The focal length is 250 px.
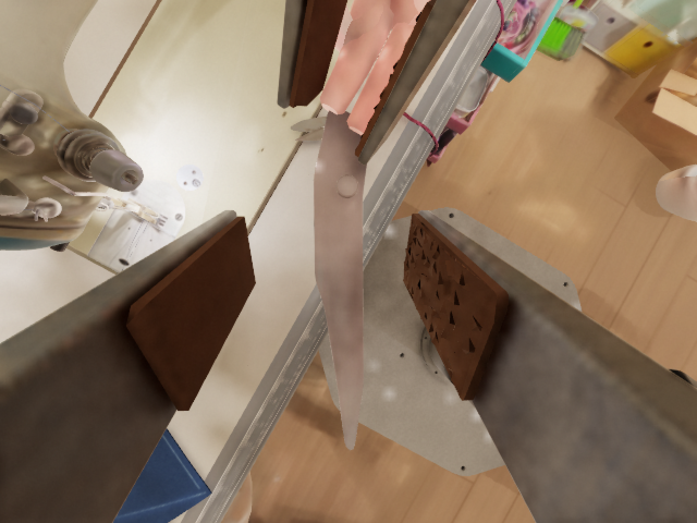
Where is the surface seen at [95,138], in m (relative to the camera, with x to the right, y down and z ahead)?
(-0.121, -0.058, 0.120)

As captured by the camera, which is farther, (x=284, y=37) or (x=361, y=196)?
(x=361, y=196)

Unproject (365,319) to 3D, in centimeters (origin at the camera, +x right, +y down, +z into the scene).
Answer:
(4.1, 14.2, 61.5)

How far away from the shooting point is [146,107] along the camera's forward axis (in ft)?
0.787

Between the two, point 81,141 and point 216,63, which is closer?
point 81,141

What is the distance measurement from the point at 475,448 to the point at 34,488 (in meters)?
0.833

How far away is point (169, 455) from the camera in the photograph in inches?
9.63

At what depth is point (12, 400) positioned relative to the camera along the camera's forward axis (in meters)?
0.024

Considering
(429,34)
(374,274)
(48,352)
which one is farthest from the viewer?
(374,274)

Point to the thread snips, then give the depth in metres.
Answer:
(306, 125), 0.246 metres

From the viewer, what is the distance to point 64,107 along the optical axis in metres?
0.111

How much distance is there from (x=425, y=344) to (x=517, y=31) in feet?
2.141

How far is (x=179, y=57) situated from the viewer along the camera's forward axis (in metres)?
0.241

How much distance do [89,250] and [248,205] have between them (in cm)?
15.4

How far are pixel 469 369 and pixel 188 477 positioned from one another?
12.89 inches

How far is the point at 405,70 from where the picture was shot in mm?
74

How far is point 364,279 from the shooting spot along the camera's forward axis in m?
0.614

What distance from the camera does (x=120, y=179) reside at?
12.3 centimetres
